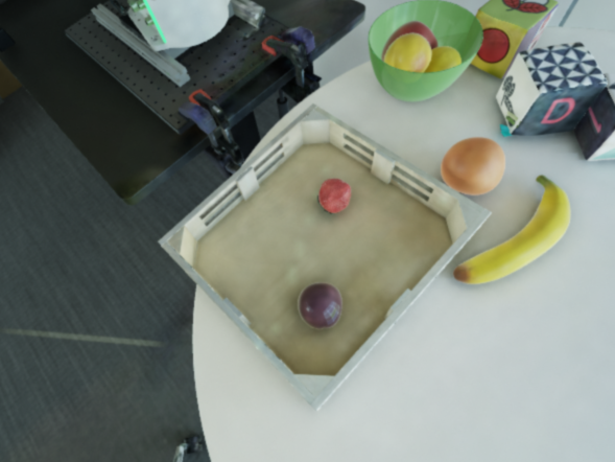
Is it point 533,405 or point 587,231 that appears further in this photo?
point 587,231

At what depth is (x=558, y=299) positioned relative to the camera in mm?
450

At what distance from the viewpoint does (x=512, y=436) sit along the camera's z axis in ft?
1.279

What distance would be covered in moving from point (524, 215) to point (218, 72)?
0.555m

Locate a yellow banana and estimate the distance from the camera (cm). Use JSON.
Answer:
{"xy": [495, 260], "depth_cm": 43.7}

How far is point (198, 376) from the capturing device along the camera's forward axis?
426 mm

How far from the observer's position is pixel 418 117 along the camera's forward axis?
0.583 m

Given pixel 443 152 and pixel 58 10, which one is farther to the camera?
pixel 58 10

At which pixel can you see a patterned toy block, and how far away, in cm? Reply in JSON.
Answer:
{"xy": [539, 102], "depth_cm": 49.4}

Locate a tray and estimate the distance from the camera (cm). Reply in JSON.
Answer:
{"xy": [251, 236], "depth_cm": 50.1}

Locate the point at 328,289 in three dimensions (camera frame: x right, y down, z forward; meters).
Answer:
(0.021, 0.068, 0.414)

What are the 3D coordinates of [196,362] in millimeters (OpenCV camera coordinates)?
(-143, 167, 433)

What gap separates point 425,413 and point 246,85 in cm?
59.2

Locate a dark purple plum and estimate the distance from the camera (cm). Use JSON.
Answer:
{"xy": [318, 308], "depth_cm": 40.2}

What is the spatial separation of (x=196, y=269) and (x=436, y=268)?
1.004ft

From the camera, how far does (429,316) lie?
448mm

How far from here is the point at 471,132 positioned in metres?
0.565

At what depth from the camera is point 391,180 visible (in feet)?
1.717

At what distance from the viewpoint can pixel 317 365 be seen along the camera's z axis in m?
0.422

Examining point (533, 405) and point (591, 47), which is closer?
point (533, 405)

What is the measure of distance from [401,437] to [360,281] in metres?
0.177
